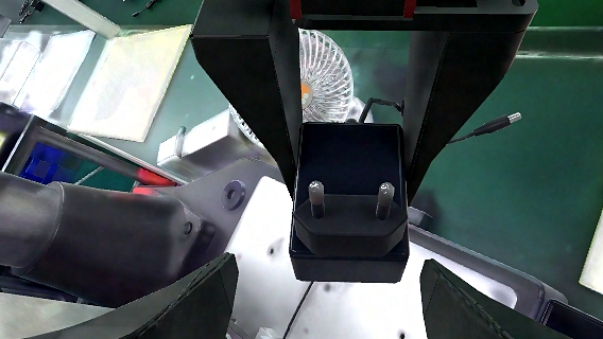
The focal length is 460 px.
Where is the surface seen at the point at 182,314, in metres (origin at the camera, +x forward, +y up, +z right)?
(0.102, -0.032, -0.026)

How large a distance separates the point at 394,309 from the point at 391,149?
276mm

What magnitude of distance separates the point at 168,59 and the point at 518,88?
828 mm

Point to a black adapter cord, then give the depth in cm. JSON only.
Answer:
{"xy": [490, 125], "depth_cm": 30.5}

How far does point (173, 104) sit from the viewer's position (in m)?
1.003

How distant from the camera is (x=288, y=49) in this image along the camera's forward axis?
5.90 inches

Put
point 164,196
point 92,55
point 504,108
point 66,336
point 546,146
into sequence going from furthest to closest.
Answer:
1. point 92,55
2. point 164,196
3. point 504,108
4. point 546,146
5. point 66,336

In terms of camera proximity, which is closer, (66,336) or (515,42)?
(66,336)

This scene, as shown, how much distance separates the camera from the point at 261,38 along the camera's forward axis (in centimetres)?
11.9

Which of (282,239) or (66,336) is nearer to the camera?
(66,336)

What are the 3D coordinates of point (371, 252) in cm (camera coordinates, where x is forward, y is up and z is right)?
(13.8, -2.6, 2.1)

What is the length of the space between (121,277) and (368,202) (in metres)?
0.507

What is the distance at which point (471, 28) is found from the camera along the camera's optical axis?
0.111m

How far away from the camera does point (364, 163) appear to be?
0.520ft

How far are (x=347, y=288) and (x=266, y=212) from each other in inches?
6.15

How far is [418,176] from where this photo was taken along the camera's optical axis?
159mm

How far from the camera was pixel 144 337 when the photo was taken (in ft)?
0.277

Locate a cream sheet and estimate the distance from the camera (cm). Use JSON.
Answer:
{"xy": [139, 63], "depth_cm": 119.0}

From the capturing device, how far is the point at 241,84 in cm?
13.1

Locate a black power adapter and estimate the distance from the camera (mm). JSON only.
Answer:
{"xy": [347, 200], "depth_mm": 134}
